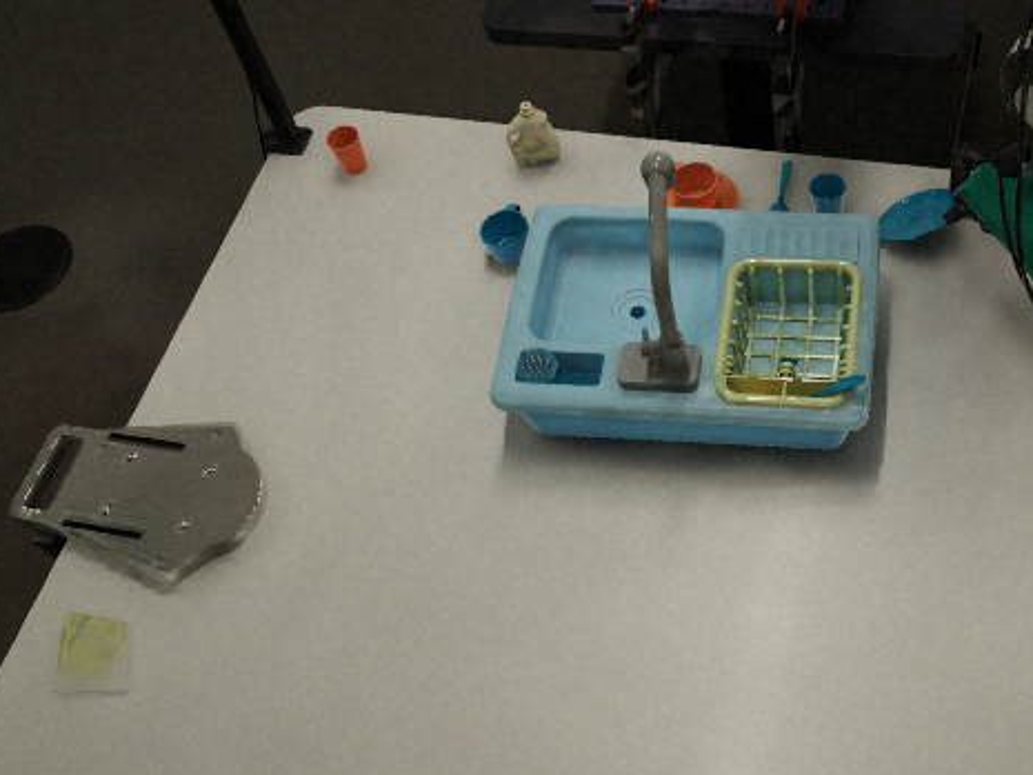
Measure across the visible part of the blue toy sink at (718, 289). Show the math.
Physical size ~ 39.0 cm
Edges: (515, 277), (877, 299)
Size in pixels = sqrt((877 - 515)**2 + (299 - 277)**2) = 363 px
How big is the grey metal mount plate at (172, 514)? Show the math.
Physical size ~ 29.1 cm
Edges: (9, 506), (268, 502)
Size in pixels = sqrt((268 - 9)**2 + (506 - 502)**2) = 259 px
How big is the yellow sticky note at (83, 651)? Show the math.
Physical size ~ 7.1 cm
Edges: (60, 651), (126, 651)
Size in pixels = 126 - 60 = 66 px
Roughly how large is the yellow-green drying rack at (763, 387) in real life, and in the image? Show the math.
Physical size ~ 14.3 cm
Edges: (719, 328), (859, 338)
Size in pixels = sqrt((859 - 719)**2 + (338 - 328)**2) = 140 px
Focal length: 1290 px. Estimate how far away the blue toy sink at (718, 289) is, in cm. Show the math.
Depth = focal length * physical size / size in pixels = 1290 * 39.0 / 363 = 138.6 cm
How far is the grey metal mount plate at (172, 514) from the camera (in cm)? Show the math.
Depth = focal length * physical size / size in pixels = 1290 * 29.1 / 259 = 144.9 cm
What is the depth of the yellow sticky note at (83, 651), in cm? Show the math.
Depth = focal length * physical size / size in pixels = 1290 * 7.1 / 66 = 138.8 cm
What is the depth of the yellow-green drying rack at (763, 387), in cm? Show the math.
Depth = focal length * physical size / size in pixels = 1290 * 14.3 / 140 = 131.8 cm
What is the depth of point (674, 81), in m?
2.313
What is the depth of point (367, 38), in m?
2.754
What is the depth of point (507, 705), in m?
1.252
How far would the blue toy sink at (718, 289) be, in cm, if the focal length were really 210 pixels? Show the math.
Depth = focal length * physical size / size in pixels = 210 * 39.0 / 363 = 22.6 cm
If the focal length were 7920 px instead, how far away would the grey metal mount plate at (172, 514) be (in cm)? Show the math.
Depth = focal length * physical size / size in pixels = 7920 * 29.1 / 259 = 889.9 cm
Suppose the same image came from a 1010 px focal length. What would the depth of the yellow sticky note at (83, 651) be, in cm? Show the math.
Depth = focal length * physical size / size in pixels = 1010 * 7.1 / 66 = 108.7 cm
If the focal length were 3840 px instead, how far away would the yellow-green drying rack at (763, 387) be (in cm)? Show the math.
Depth = focal length * physical size / size in pixels = 3840 * 14.3 / 140 = 392.2 cm
